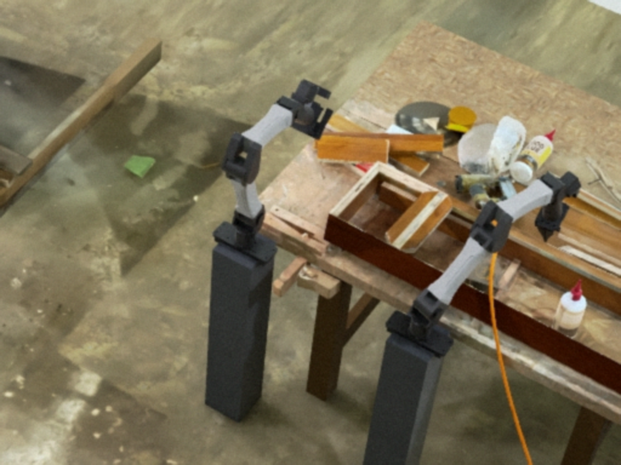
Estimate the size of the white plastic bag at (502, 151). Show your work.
Physical size: about 18.9 cm
Edges: (493, 173), (517, 119)
Size in pixels = sqrt((517 - 493)^2 + (173 - 119)^2) = 59 px
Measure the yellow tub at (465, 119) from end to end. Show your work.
Physical size: about 10.1 cm
Edges: (460, 135), (463, 106)
Size in pixels = sqrt((463 - 460)^2 + (135 - 106)^2) = 29 px
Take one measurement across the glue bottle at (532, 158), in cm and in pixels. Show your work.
Physical size: about 7.4 cm
Edges: (522, 151), (540, 165)
Size in pixels = sqrt((540 - 522)^2 + (165 - 151)^2) = 23 px
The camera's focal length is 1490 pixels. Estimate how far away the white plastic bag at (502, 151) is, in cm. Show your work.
Depth = focal length * physical size / size in pixels = 1490 * 18.9 / 59 = 477.3 cm
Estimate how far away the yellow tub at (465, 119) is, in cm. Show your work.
Depth = focal length * physical size / size in pixels = 1490 * 10.1 / 29 = 518.9 cm
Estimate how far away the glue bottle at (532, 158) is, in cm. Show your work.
Depth = focal length * physical size / size in pixels = 1490 * 7.4 / 23 = 479.4 cm
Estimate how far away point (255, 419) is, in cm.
506.4
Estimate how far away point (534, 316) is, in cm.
443.0
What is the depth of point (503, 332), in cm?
434.3
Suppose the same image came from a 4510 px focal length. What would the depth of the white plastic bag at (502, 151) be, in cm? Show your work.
Depth = focal length * physical size / size in pixels = 4510 * 18.9 / 59 = 1444.7 cm
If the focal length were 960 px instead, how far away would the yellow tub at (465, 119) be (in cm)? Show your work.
Depth = focal length * physical size / size in pixels = 960 * 10.1 / 29 = 334.3 cm
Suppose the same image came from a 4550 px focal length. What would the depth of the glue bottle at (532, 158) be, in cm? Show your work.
Depth = focal length * physical size / size in pixels = 4550 * 7.4 / 23 = 1463.9 cm
